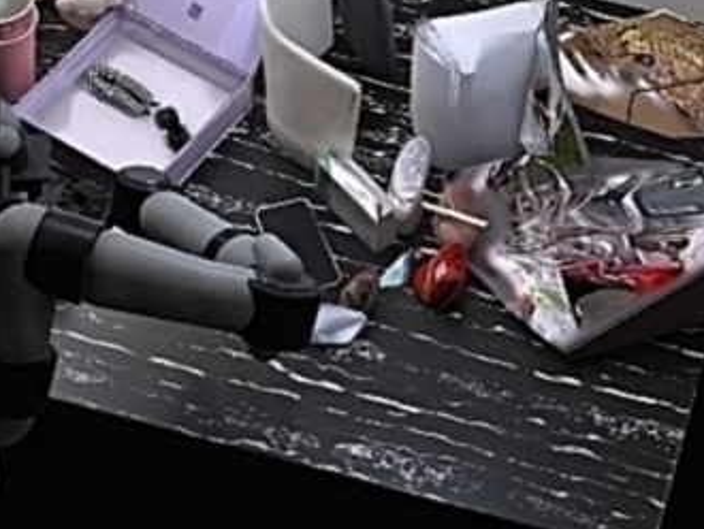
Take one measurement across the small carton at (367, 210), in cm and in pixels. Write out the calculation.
Physical span ≈ 14.2 cm
Endpoints: (316, 161), (396, 238)
Span in pixels = √((396 - 316)² + (238 - 161)²) = 111 px
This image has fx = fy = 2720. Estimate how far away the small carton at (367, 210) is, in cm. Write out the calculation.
Distance from the camera = focal length · physical span / span in pixels = 2720 · 14.2 / 111 = 348.0 cm
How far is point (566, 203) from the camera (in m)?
3.41
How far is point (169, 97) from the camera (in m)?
3.61
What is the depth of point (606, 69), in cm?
368.2
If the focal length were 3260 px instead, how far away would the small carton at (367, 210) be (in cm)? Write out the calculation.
Distance from the camera = focal length · physical span / span in pixels = 3260 · 14.2 / 111 = 417.0 cm
